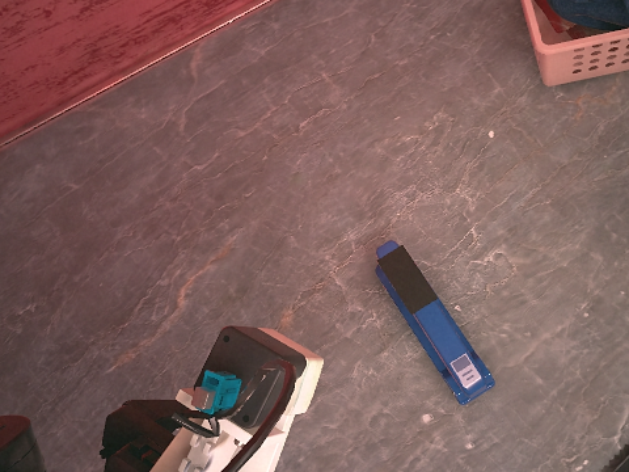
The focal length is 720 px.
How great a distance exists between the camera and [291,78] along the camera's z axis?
79.4 cm

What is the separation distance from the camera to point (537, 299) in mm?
649

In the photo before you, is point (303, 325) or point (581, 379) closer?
point (581, 379)

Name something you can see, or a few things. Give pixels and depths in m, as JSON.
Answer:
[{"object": "blue stapler", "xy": [451, 352], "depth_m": 0.608}]

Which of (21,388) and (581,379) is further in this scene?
(21,388)

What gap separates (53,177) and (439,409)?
49.2 cm

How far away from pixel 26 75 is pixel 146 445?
60.7cm

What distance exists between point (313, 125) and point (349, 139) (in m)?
0.043

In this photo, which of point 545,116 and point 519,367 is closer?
point 519,367

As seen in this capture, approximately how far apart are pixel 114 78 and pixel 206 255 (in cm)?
26.9

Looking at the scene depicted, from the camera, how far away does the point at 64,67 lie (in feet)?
2.728

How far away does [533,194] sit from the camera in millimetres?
684

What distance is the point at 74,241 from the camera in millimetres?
782

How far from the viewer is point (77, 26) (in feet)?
2.587

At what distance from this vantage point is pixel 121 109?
83.2cm

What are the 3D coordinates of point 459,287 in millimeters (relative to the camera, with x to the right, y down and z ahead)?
(135, 48, 669)

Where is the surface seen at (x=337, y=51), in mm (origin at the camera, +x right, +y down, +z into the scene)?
(25, -202, 793)

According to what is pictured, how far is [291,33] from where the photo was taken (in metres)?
0.816
